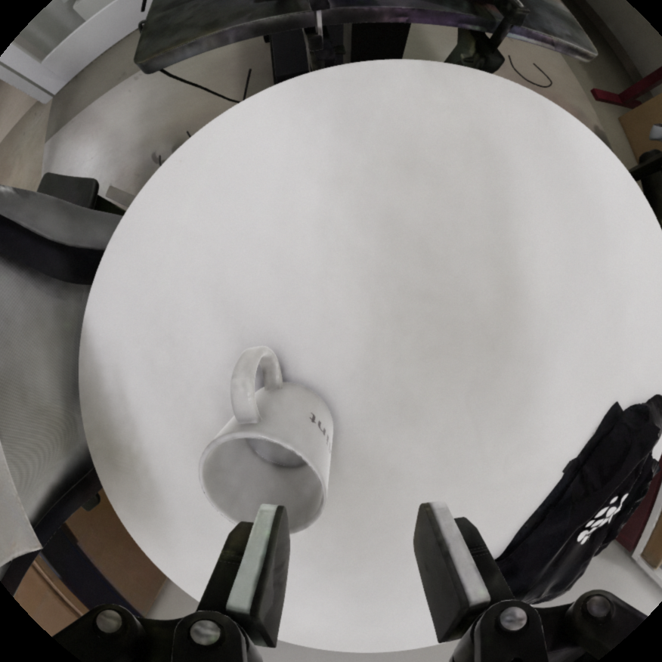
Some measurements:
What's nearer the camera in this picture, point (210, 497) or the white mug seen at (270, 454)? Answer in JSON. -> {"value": "point (210, 497)"}
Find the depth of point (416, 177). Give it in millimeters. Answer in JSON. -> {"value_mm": 222}
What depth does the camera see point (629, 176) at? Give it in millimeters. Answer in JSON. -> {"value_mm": 204}
